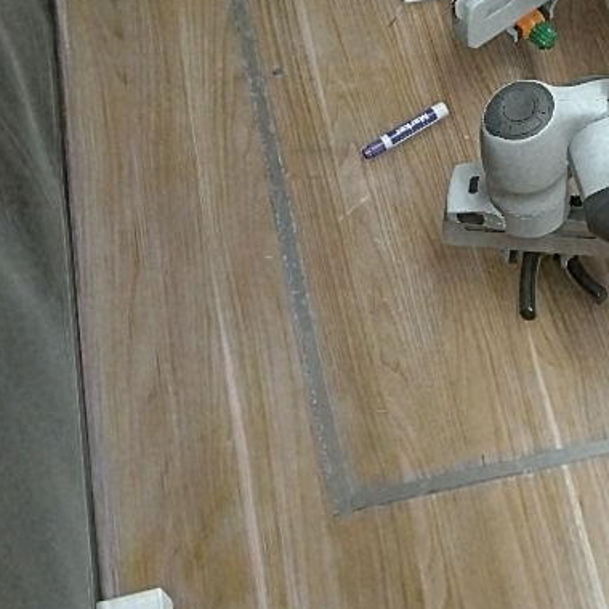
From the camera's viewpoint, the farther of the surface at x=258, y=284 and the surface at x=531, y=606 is the surface at x=258, y=284.
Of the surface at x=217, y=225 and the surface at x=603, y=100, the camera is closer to the surface at x=603, y=100.
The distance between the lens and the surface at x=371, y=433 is 1.6 m.
